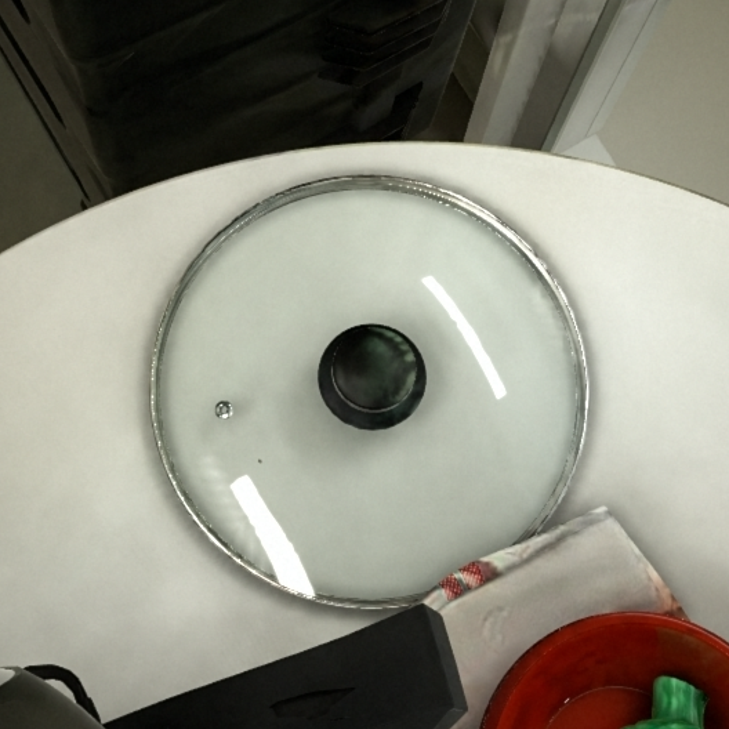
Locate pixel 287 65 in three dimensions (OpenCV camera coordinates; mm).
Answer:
(-59, -230, 1185)

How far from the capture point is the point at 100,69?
101.1 centimetres

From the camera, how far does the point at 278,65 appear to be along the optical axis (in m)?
1.174

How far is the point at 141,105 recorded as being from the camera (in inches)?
43.18

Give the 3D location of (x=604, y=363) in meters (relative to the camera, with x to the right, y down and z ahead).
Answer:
(0.137, 0.000, 0.885)

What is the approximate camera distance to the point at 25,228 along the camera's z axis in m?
1.641

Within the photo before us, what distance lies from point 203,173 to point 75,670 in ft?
0.953

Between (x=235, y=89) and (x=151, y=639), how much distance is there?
485 millimetres

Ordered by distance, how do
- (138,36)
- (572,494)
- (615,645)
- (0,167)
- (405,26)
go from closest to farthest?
(615,645), (572,494), (138,36), (405,26), (0,167)

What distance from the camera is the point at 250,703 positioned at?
1.783 ft

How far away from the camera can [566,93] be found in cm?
143.2

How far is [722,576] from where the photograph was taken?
0.863 metres

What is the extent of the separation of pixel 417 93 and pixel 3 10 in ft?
1.301

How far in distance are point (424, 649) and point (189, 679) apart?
0.342m

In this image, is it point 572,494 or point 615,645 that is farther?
point 572,494

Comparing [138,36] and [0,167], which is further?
[0,167]

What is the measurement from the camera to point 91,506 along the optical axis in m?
0.855
